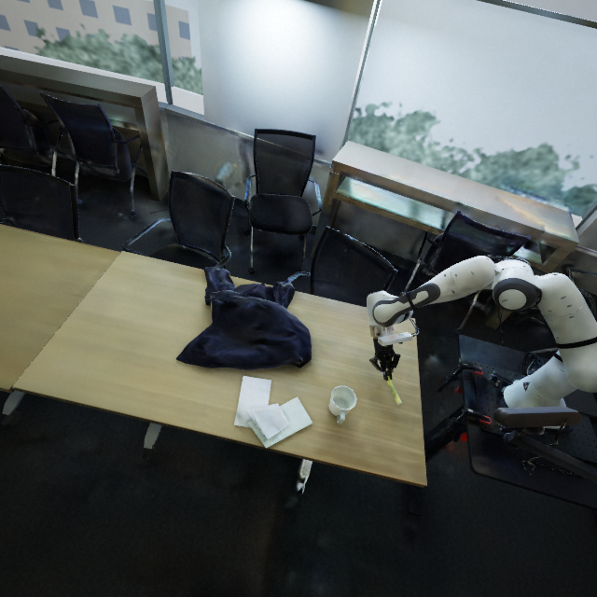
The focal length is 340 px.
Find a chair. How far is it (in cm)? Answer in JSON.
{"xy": [284, 215], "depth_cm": 251.0}
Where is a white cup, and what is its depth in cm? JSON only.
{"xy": [338, 401], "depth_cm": 132.0}
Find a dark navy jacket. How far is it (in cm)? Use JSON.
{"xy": [239, 316], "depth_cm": 146.4}
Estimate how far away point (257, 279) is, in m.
2.721
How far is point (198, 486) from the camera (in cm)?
170.8
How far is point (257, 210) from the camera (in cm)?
251.1
